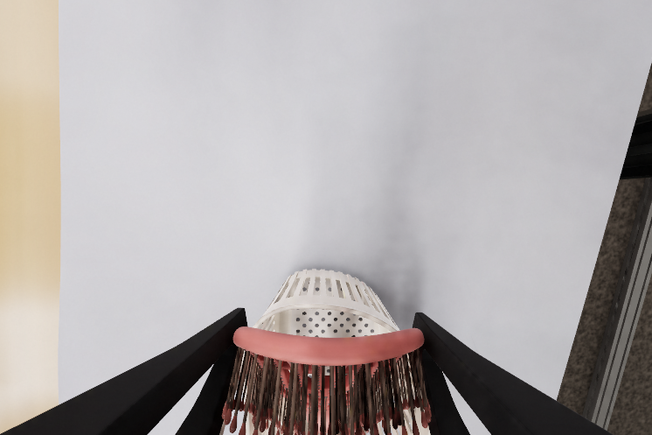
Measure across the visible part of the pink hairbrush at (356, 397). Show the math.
Physical size ≈ 6.8 cm
Opposite edges: (227, 396), (427, 398)
Apparent size = √((427 - 227)² + (398 - 396)²) = 200 px
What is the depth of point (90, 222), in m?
0.229
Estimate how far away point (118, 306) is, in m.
0.241
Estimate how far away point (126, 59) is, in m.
0.212
